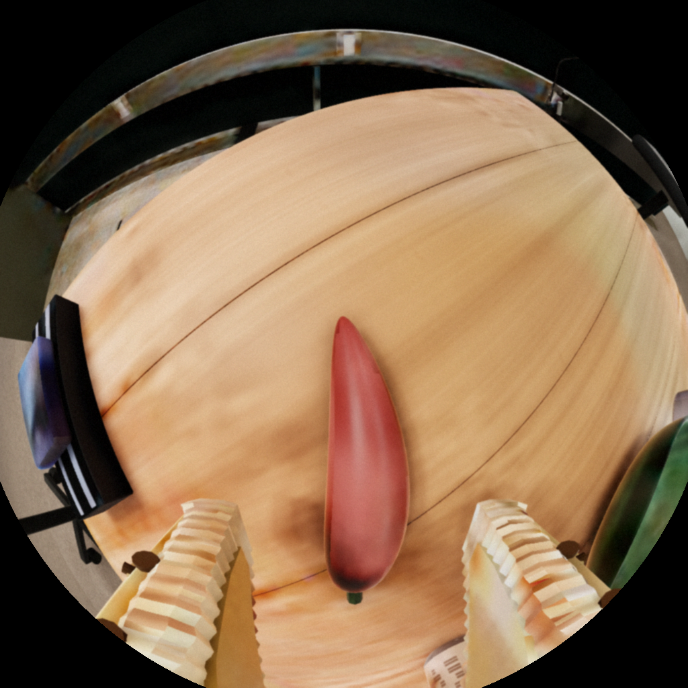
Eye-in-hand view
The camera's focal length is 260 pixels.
### What up/down adjustment of the end effector, in its own frame, centers it on the spot at pixel <581, 230>?
up by 17.0 cm

### What up/down adjustment of the end effector, in its own frame, centers it on the spot at pixel <132, 248>?
up by 14.0 cm

### What up/down adjustment of the end effector, in its own frame, centers it on the spot at pixel <411, 529>?
down by 3.1 cm

### what sideways move puts the gripper in line with the spot at pixel <411, 529>?
right by 3.0 cm

### From the wrist camera, does the spot at pixel <581, 230> show up left or right of the gripper?
right

### For alignment with the spot at pixel <132, 248>, what lateral step should the arm take?
left by 17.4 cm

### Given the gripper's current pointing direction, how far ahead of the fingertips is the spot at pixel <581, 230>?
7.6 cm

